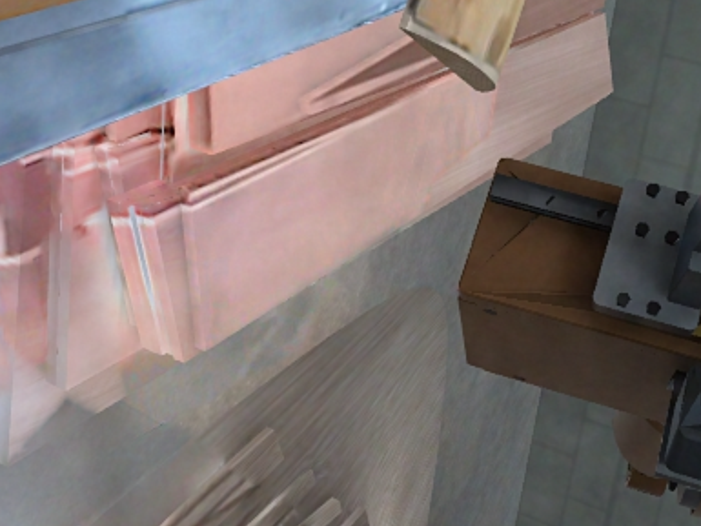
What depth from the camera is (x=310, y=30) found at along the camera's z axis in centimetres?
48.3

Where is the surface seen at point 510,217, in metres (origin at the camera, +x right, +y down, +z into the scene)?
(0.046, -0.013, 0.317)

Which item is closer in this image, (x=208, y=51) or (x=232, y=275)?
(x=208, y=51)

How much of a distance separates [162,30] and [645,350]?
0.671 ft

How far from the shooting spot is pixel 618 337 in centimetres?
30.0

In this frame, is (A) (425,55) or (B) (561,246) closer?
(B) (561,246)

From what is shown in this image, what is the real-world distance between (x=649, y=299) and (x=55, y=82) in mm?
197

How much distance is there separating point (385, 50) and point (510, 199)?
4.945 feet

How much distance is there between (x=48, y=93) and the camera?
35.8 centimetres

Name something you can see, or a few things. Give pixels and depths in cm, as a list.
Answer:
- wooden block [447,8]: 56.3 cm
- pink board [388,182]: 191.2 cm

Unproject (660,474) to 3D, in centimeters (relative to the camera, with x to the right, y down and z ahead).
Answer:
(8.0, 5.4, 28.4)

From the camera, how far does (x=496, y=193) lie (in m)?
0.313

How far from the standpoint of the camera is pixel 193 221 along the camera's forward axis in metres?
1.429

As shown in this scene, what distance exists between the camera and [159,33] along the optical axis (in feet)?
1.298

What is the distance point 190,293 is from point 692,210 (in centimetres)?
125.9

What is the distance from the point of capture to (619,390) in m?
0.350

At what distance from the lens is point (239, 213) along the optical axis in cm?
151.9

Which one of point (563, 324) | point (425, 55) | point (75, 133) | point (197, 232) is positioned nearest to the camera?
point (563, 324)
